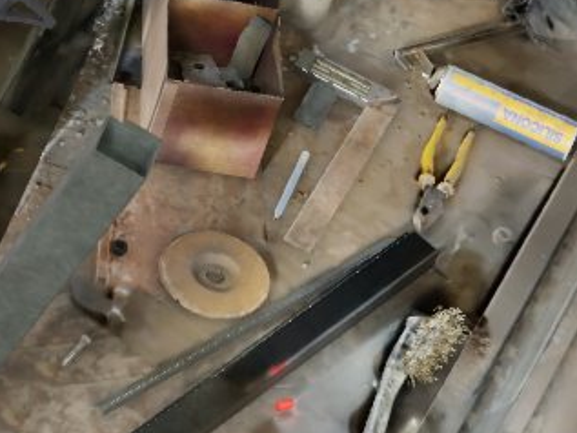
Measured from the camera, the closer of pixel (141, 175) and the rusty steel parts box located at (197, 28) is pixel (141, 175).
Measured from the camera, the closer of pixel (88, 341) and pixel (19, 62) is pixel (88, 341).
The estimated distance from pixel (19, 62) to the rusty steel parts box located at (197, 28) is 1.17 metres.
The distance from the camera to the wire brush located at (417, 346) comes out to 4.04 metres.
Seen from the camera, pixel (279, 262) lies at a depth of 4.12 metres.
